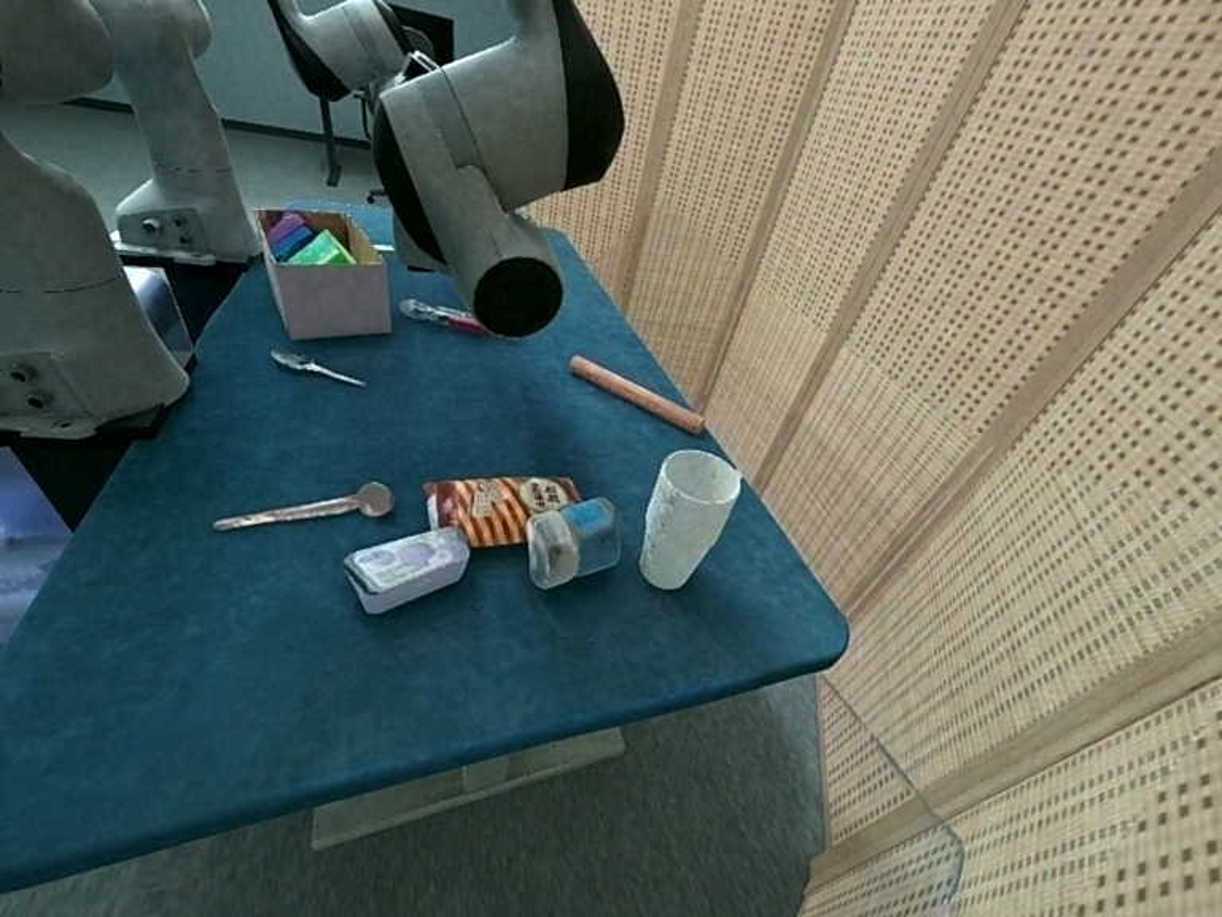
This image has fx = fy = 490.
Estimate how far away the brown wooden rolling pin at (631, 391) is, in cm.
82.4
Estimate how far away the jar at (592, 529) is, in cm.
49.0
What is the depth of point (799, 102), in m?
1.36
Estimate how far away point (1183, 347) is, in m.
0.60
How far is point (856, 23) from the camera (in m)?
1.19
